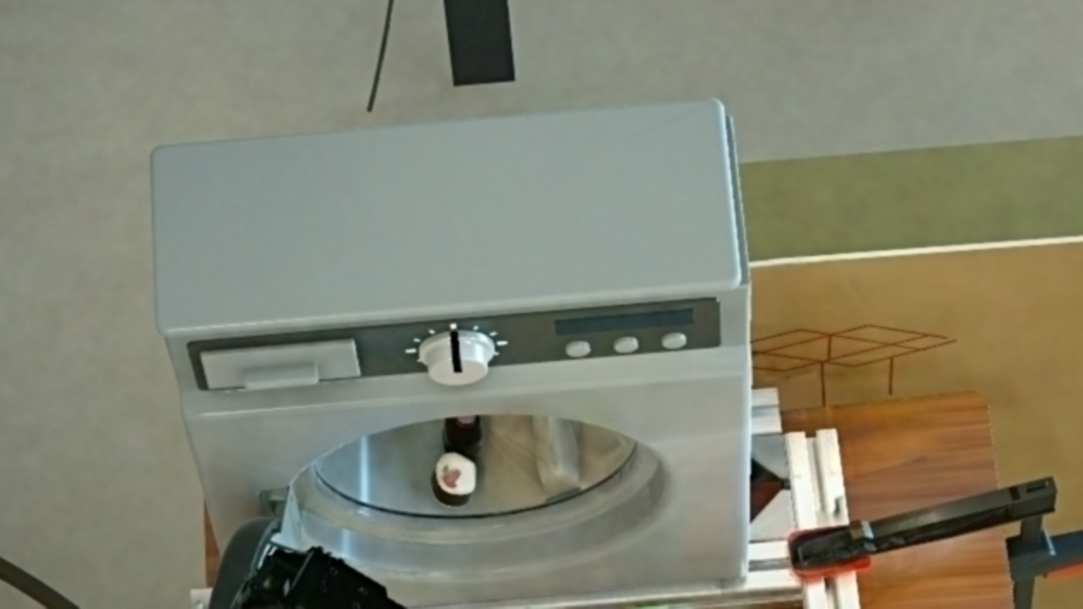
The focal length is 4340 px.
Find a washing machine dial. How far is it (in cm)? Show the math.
Position in the image: (462, 347)
Endpoints: (419, 357), (491, 357)
Size in the image = 491 − 419 = 72 px
Physical size ≈ 4.8 cm
Depth = focal length × physical size ÷ size in the image = 4340 × 4.8 ÷ 72 = 289.3 cm
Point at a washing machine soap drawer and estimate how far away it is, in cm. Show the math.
Position in the image: (243, 366)
Endpoints: (204, 372), (357, 359)
Size in the image = √((357 − 204)² + (372 − 359)²) = 154 px
Physical size ≈ 10.2 cm
Depth = focal length × physical size ÷ size in the image = 4340 × 10.2 ÷ 154 = 287.5 cm
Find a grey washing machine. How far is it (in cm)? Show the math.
Position in the image: (406, 241)
Endpoints: (177, 384), (749, 336)
Size in the image = √((749 − 177)² + (384 − 336)²) = 574 px
Physical size ≈ 38.4 cm
Depth = focal length × physical size ÷ size in the image = 4340 × 38.4 ÷ 574 = 290.3 cm
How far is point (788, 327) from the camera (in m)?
3.290
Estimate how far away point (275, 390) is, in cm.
291.5
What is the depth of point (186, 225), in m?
2.869
